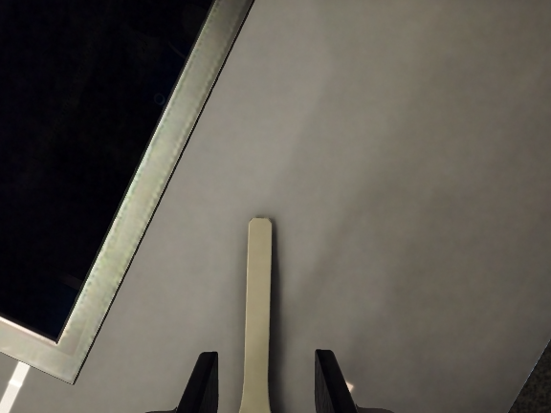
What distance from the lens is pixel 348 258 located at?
0.502ft

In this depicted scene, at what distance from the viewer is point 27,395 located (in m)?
0.154

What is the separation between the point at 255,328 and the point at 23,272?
0.153 metres

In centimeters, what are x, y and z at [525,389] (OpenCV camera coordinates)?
(85.7, 62.9, 109.5)

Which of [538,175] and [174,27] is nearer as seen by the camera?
[538,175]

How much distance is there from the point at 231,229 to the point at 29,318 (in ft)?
0.374

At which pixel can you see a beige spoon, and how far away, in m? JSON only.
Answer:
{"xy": [256, 320], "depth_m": 0.145}

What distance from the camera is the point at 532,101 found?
0.491ft

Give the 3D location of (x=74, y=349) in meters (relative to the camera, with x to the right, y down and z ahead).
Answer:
(-0.099, 0.070, 0.151)

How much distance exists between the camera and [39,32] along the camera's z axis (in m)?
0.457

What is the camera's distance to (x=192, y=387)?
3.52 inches

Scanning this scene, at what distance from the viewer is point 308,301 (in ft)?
0.505

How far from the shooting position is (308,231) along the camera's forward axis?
0.151 metres

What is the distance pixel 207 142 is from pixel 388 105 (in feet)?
0.286

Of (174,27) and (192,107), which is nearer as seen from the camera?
(192,107)

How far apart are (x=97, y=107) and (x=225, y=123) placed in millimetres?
425

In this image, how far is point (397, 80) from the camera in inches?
5.79
